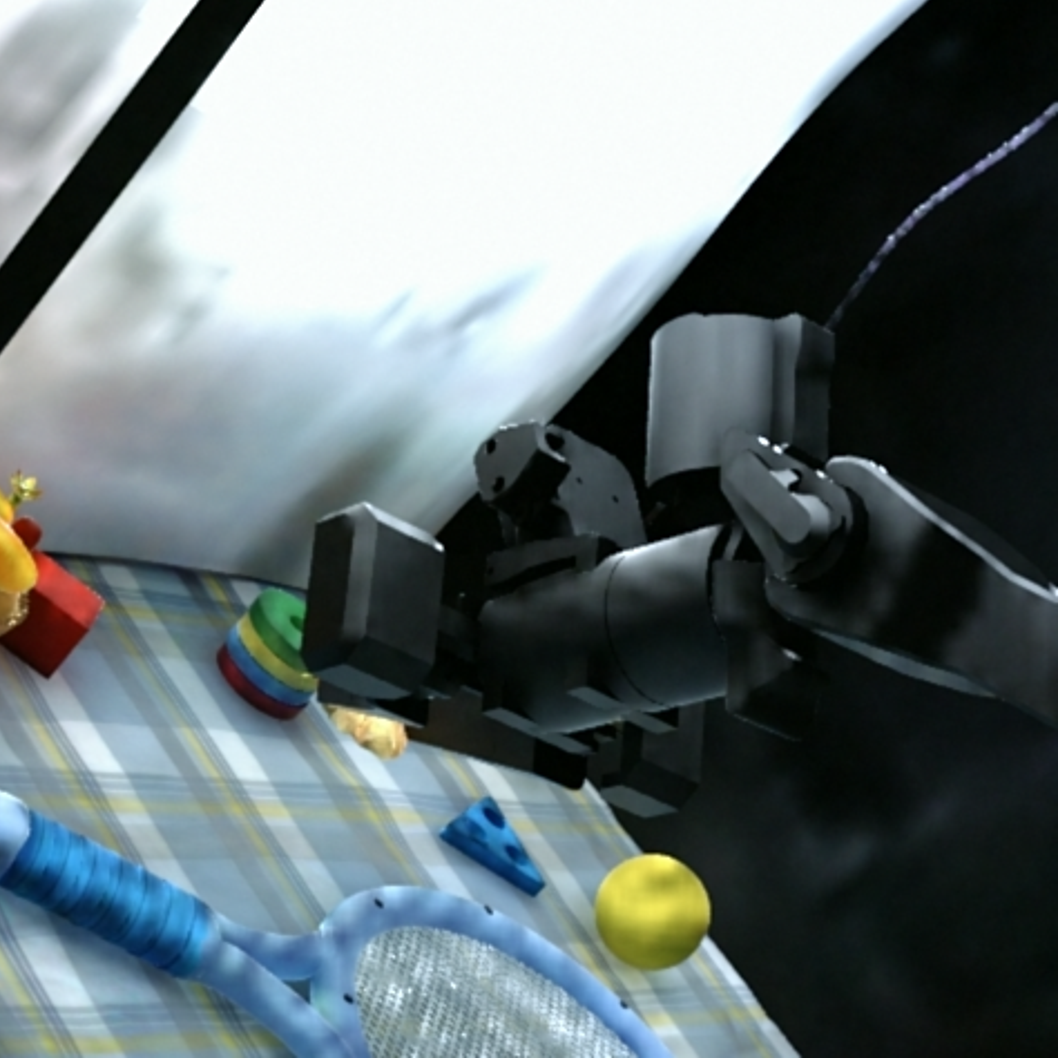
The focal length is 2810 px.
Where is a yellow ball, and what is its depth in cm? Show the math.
Position in the image: (639, 893)
Edge pixels: (611, 953), (691, 872)
Span in the image = √((691 − 611)² + (953 − 872)²) = 114 px
Real span ≈ 4.9 cm
Distance = focal length × real span ÷ span in the image = 2810 × 4.9 ÷ 114 = 120.8 cm
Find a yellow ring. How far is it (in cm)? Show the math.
Position in the image: (309, 681)
Edge pixels: (238, 625), (310, 691)
Span in the image = √((310 − 238)² + (691 − 625)²) = 98 px
Real span ≈ 4.1 cm
Distance = focal length × real span ÷ span in the image = 2810 × 4.1 ÷ 98 = 117.6 cm
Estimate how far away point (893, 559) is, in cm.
87.7
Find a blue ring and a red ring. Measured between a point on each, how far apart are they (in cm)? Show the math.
Blue ring: pixel (273, 690), depth ≈ 117.5 cm
Red ring: pixel (266, 701), depth ≈ 117.6 cm
Gap across the image ≈ 0.6 cm
Depth gap = 117.6 − 117.5 = 0.1 cm
Straight-line distance = √(gap across the image² + depth gap²) = √(0.6² + 0.1²) = 0.6 cm
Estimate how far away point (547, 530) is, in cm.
101.5
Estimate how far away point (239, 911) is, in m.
1.05
